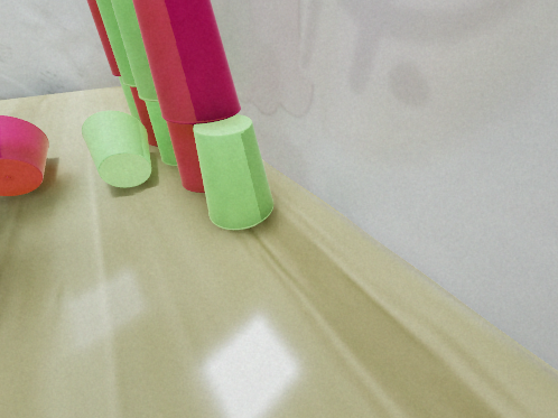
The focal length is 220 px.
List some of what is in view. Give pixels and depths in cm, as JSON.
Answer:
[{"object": "pink cup", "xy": [195, 68], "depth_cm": 14.3}, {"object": "green cup", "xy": [127, 138], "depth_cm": 24.6}]

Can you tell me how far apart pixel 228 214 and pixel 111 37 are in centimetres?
21.7

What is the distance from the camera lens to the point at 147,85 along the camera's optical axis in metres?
0.199

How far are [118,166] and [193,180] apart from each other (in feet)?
0.237

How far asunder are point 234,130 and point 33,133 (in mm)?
274

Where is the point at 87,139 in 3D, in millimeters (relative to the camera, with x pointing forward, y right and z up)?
(254, -200, 77)

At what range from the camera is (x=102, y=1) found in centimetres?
20.6

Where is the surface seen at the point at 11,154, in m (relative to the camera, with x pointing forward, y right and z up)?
(0.240, -0.253, 0.056)

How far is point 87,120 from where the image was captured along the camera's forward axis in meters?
0.264

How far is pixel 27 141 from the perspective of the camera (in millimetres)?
263

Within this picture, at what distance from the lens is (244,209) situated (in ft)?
0.617

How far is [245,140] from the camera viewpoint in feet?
0.522

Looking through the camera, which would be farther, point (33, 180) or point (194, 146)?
point (33, 180)

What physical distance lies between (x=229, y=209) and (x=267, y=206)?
34 mm

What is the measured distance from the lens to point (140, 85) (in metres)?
0.202

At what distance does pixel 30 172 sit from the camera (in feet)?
0.822

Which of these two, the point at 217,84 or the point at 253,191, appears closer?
the point at 217,84

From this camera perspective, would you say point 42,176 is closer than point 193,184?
No
